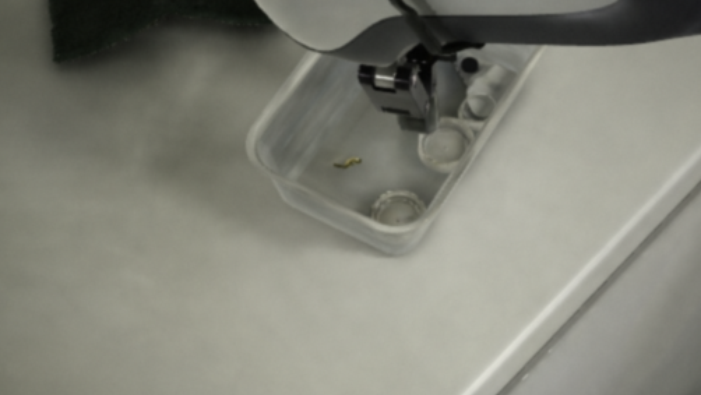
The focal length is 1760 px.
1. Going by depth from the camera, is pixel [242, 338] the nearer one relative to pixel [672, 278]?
yes
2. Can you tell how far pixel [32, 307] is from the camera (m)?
roughly 0.963m
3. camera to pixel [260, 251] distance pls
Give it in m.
roughly 0.973m
